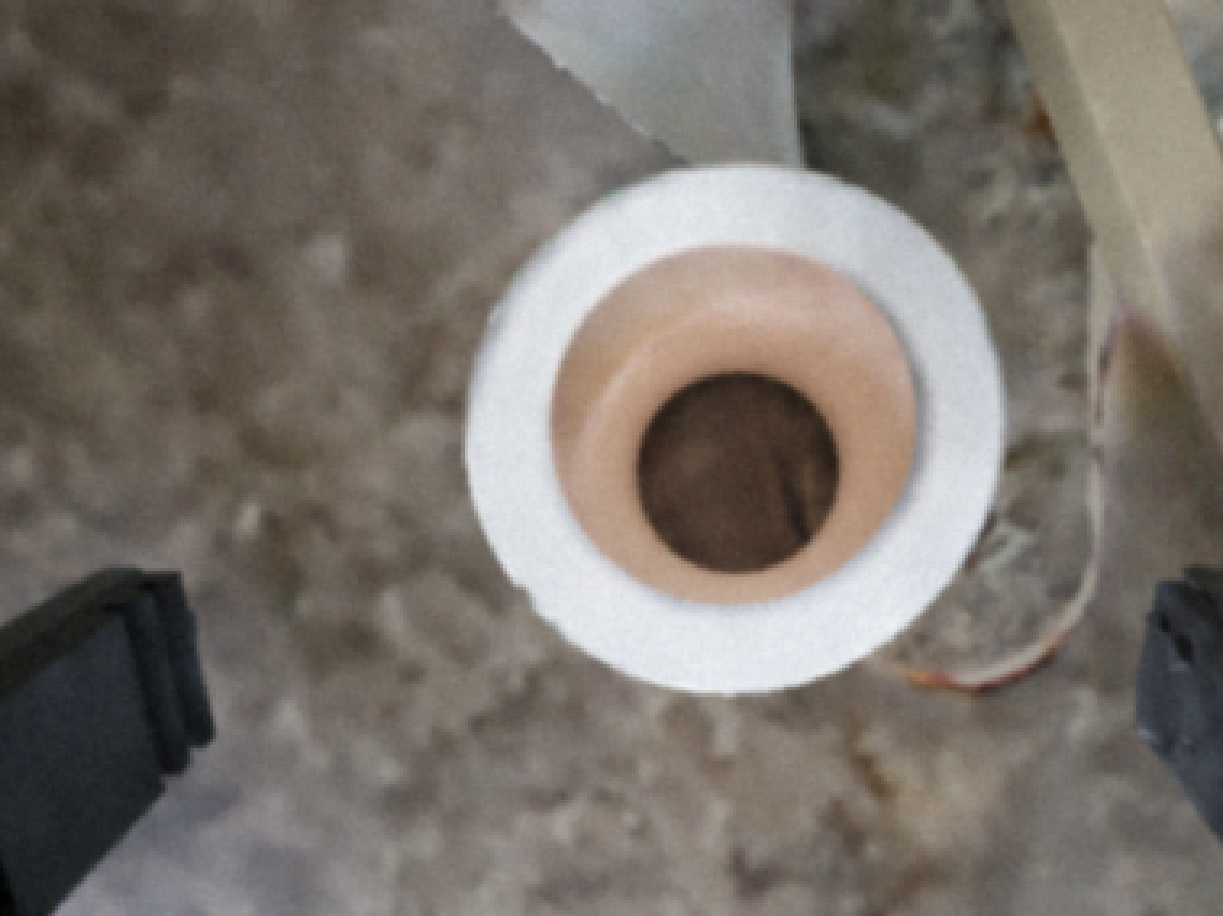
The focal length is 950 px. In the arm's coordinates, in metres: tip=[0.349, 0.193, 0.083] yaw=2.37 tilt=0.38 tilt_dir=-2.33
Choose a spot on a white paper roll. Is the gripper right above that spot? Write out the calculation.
White paper roll: at (653, 269)
Where the gripper would land: (690, 618)
Error right in the picture ≈ -0.005 m
Error up in the picture ≈ 0.047 m
Picture right, in the arm's axes = (cos(yaw), sin(yaw)) = (cos(2.37), sin(2.37)) = (-0.717, 0.697)
Picture up, in the arm's axes = (-sin(yaw), cos(yaw)) = (-0.697, -0.717)
Move = error right * picture right + error up * picture up = -0.005 * (-0.717, 0.697) + 0.047 * (-0.697, -0.717) = (-0.029, -0.037) m
New position = tip + move = (0.349, 0.193) + (-0.029, -0.037) = (0.320, 0.156) m
Distance to move = sqrt((-0.029)^2 + (-0.037)^2) = 0.047 m
Lined up (within 0.02 m)? 0.047 >= 0.02, so no
